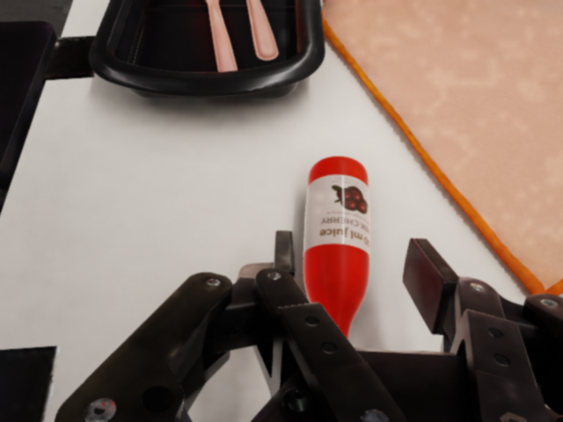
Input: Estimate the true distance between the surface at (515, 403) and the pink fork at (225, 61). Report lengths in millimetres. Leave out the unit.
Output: 261
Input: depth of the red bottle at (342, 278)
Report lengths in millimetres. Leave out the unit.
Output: 170
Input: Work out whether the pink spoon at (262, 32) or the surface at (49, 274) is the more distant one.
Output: pink spoon at (262, 32)
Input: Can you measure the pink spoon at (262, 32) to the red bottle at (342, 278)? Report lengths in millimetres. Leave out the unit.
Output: 212
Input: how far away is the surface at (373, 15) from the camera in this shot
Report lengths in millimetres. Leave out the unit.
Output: 316
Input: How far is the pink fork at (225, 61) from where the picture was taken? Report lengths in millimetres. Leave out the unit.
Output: 275
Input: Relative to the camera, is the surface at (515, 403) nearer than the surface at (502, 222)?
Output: Yes.
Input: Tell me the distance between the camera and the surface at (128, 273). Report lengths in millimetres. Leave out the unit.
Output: 202
